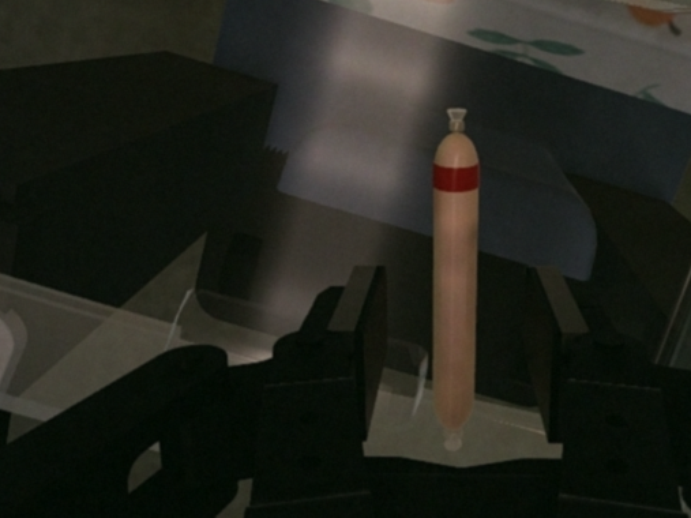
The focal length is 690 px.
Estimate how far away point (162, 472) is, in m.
0.110
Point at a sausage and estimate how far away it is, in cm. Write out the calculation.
Pixel: (457, 374)
Endpoints: (455, 109), (455, 429)
Span in the image = 429 - 109 = 320 px
Real span ≈ 8.2 cm
Depth = focal length · real span / span in the image = 690 · 8.2 / 320 = 17.7 cm
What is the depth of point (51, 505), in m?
0.081
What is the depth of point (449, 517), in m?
0.076
